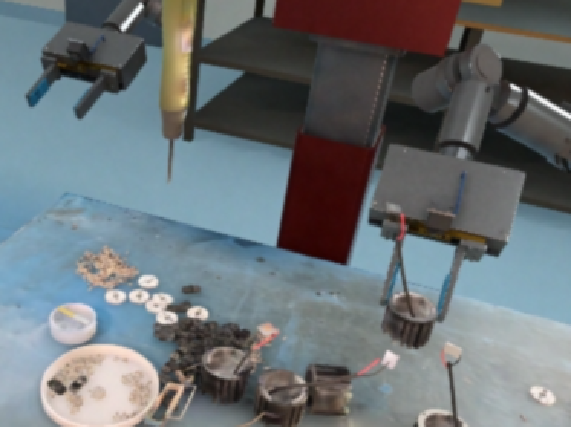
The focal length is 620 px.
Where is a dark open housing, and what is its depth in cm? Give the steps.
Location: (401, 329)
Endpoints: (400, 347), (417, 294)
Span in pixels = √((417 − 400)² + (347 − 294)²) = 56 px
Real span ≈ 6.1 cm
Distance from the camera = focal length × real span / span in pixels = 620 × 6.1 / 56 = 67.5 cm
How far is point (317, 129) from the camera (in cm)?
104.5
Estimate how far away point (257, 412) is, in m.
0.614
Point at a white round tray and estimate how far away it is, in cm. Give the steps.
Location: (83, 421)
Endpoints: (41, 389), (159, 389)
Span in pixels = 159 − 41 = 118 px
Real span ≈ 11.8 cm
Distance from the camera = focal length × real span / span in pixels = 620 × 11.8 / 118 = 62.0 cm
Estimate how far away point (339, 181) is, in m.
1.067
